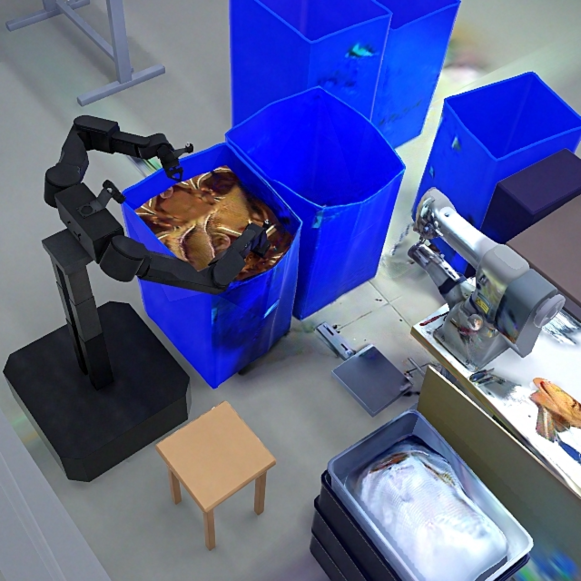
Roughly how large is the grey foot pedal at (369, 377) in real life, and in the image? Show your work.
Actual span ≈ 29.2 cm
Opposite edges: (350, 357), (393, 401)
Span in pixels = √((393 - 350)² + (401 - 357)²) = 62 px
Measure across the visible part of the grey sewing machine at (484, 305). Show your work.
Actual span ≈ 52.8 cm
Opposite edges: (415, 249), (534, 345)
Span in pixels = √((534 - 415)² + (345 - 249)²) = 153 px
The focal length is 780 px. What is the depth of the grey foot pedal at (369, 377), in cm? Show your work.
Depth = focal length × actual span / span in pixels = 780 × 29.2 / 62 = 367.4 cm
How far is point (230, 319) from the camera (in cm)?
314.2
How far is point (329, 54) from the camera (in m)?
3.698
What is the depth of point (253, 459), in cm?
282.0
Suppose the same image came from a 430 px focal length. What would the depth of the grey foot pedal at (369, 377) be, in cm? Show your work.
Depth = focal length × actual span / span in pixels = 430 × 29.2 / 62 = 202.5 cm
